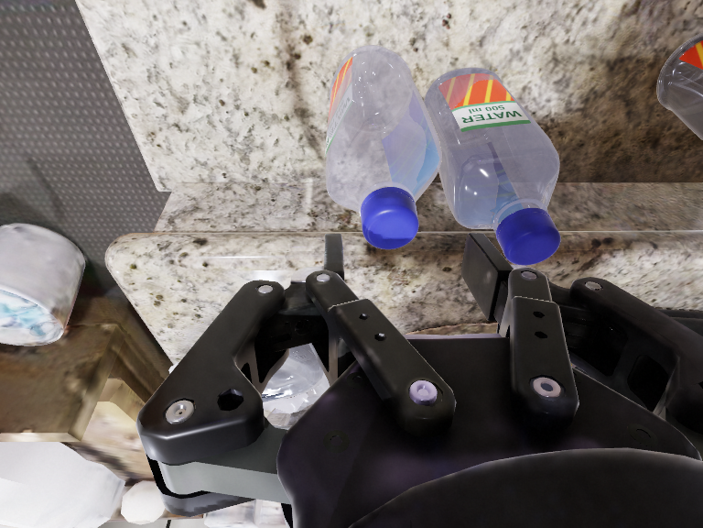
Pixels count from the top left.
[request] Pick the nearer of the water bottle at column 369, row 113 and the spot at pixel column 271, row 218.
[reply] the water bottle at column 369, row 113
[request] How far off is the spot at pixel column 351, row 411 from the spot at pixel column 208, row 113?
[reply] approx. 32.6 cm
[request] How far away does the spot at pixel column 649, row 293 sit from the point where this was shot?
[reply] approx. 35.5 cm
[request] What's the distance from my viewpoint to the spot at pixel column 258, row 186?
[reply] approx. 38.2 cm
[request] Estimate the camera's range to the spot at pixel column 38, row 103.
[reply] approx. 116.2 cm
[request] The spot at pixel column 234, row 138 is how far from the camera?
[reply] approx. 35.1 cm
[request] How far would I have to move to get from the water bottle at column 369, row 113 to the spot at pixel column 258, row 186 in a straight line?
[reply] approx. 20.0 cm
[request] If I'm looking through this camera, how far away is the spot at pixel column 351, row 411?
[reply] approx. 7.9 cm
